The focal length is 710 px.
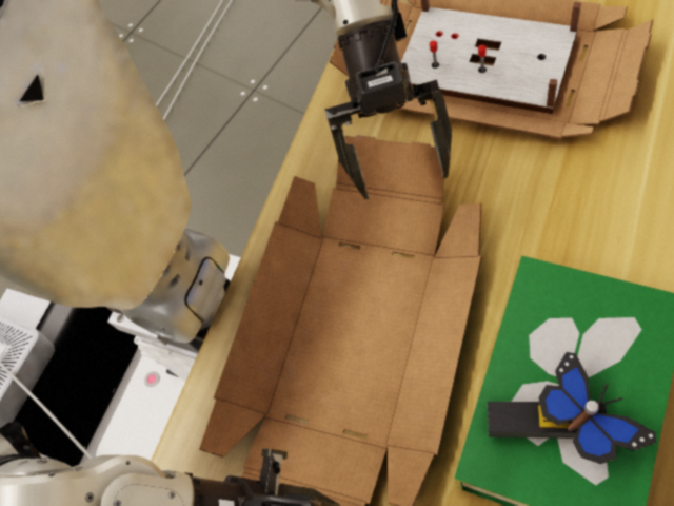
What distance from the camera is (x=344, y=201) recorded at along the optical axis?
808 millimetres

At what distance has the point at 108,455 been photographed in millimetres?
444

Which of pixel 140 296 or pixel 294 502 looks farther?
pixel 140 296

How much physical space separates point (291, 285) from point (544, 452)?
0.316 m

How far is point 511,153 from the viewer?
0.814 metres

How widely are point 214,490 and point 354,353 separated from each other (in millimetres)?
299

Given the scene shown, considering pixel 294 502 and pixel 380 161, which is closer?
pixel 294 502

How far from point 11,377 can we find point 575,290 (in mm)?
1094

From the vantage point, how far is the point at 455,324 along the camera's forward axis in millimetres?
714

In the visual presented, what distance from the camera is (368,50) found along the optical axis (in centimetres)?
62.2

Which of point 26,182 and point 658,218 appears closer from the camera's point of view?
point 26,182

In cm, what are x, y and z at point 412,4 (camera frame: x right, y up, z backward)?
(9.9, 32.5, -93.5)

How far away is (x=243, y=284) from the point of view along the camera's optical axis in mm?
807

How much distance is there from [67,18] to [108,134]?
85mm

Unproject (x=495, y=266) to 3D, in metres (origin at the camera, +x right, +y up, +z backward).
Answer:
(0.168, -0.014, -0.758)

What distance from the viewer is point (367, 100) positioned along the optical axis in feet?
1.913

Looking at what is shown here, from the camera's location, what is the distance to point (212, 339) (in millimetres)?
784
